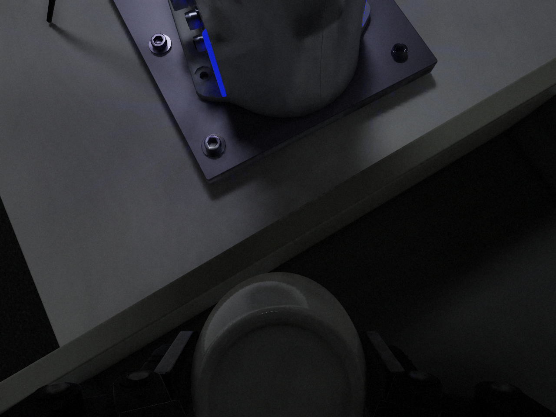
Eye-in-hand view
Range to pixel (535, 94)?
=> 29.2 cm
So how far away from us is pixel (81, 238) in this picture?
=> 36.2 cm
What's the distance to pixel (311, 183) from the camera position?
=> 37.2 cm
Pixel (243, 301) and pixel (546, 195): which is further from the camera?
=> pixel (546, 195)
